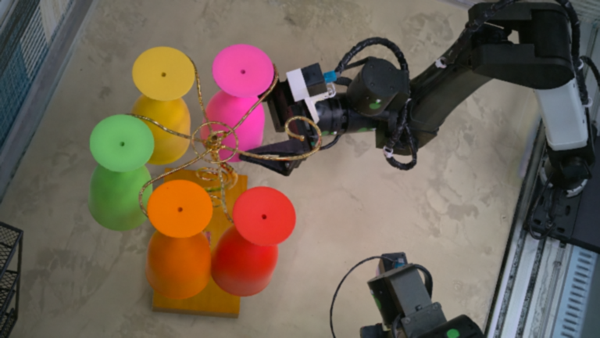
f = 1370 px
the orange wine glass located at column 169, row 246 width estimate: 0.07 m
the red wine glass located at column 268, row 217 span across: 0.07 m
